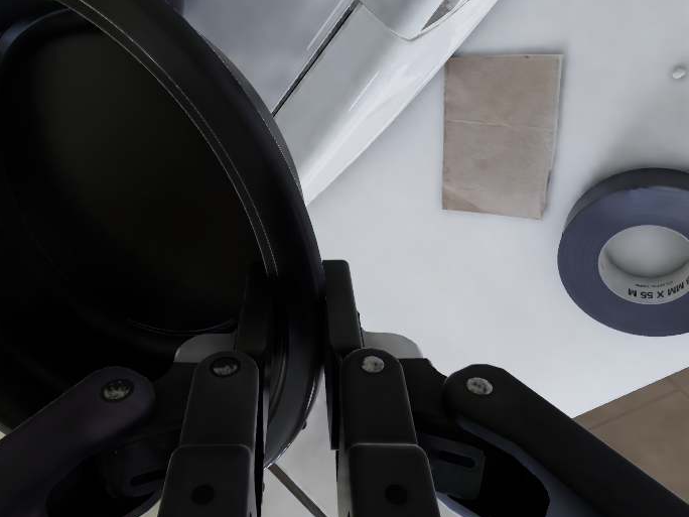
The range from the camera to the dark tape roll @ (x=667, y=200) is 49.3 cm.
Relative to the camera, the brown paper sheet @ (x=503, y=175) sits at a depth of 59.6 cm.
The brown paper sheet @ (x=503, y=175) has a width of 10.9 cm.
